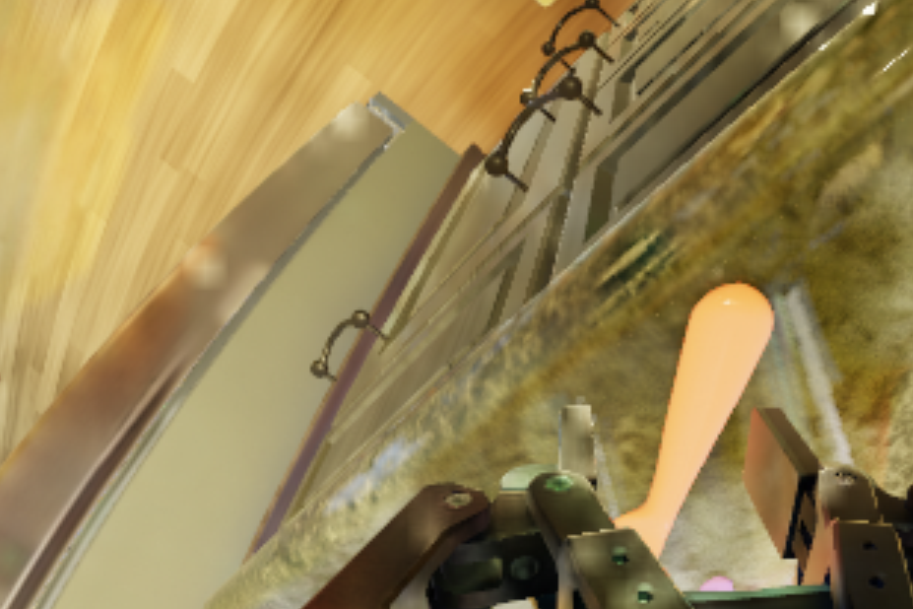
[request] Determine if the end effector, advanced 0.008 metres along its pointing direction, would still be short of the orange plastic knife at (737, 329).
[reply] yes
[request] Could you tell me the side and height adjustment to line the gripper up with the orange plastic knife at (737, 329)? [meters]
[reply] 0.021 metres right, then 0.023 metres up
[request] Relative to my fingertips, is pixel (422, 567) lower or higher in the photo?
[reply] lower
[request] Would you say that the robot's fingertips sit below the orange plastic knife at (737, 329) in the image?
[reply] yes
